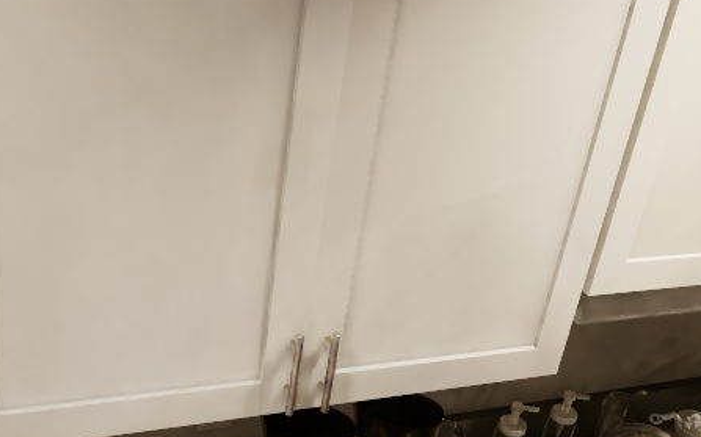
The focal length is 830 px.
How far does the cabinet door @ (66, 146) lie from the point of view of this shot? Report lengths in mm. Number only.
898
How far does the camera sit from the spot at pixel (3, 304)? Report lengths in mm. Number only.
952
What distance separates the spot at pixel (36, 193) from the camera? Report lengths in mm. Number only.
909
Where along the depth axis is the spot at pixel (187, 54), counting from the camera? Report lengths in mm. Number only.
903
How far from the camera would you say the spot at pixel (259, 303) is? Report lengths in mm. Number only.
1086
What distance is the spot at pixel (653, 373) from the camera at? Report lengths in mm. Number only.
1987
